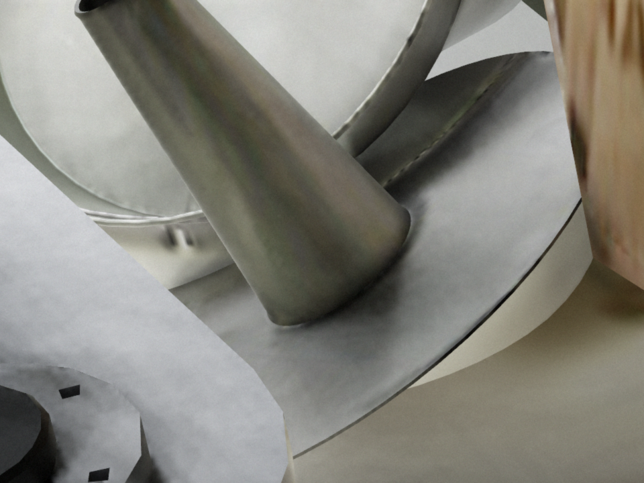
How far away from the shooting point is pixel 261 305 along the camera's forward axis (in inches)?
43.13

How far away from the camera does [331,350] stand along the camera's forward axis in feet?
3.41

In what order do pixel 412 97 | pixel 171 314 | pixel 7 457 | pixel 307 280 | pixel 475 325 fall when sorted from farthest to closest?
pixel 412 97
pixel 307 280
pixel 475 325
pixel 171 314
pixel 7 457

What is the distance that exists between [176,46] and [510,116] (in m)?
0.12

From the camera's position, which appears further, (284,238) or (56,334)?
(284,238)

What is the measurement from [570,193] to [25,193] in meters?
0.23

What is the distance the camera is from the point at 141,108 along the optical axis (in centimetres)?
104.5

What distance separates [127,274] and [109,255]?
0.01 meters

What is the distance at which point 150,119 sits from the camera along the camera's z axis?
1046 mm

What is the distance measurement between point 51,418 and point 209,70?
326 mm

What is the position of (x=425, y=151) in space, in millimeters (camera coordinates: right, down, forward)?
(33, -29, 1110)

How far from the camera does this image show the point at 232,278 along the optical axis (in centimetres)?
112.7

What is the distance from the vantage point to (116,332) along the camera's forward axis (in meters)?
0.77

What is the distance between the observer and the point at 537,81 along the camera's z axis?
3.604 feet

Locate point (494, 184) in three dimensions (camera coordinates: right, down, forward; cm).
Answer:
(5.3, -1.7, 105.8)

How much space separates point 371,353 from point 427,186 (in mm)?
87

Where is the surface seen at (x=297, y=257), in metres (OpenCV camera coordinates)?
(-0.007, 0.005, 1.054)

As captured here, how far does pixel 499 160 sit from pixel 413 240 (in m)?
0.04

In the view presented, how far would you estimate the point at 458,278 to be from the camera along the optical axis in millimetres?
1022

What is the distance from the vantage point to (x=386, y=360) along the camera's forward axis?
1010 millimetres

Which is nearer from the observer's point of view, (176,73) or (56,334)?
(56,334)

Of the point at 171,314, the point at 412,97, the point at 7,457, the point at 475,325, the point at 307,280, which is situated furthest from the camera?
the point at 412,97

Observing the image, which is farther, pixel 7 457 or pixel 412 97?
pixel 412 97
